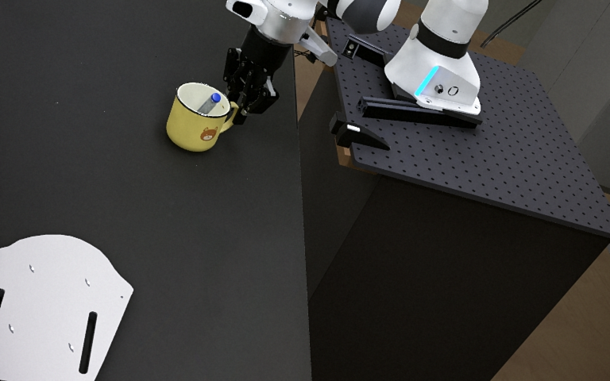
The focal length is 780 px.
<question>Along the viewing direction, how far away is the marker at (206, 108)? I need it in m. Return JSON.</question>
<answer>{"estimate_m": 1.25}</answer>
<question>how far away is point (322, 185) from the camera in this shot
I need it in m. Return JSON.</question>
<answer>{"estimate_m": 1.78}</answer>
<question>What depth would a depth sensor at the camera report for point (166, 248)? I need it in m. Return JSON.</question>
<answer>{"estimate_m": 1.11}</answer>
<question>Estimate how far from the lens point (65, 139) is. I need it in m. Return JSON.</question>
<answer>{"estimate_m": 1.21}</answer>
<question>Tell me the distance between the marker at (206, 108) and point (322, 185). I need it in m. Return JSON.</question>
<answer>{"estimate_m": 0.58}</answer>
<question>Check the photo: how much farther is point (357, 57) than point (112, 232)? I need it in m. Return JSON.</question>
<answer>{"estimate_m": 0.64}</answer>
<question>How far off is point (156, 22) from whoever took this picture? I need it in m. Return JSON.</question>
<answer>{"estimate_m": 1.59}</answer>
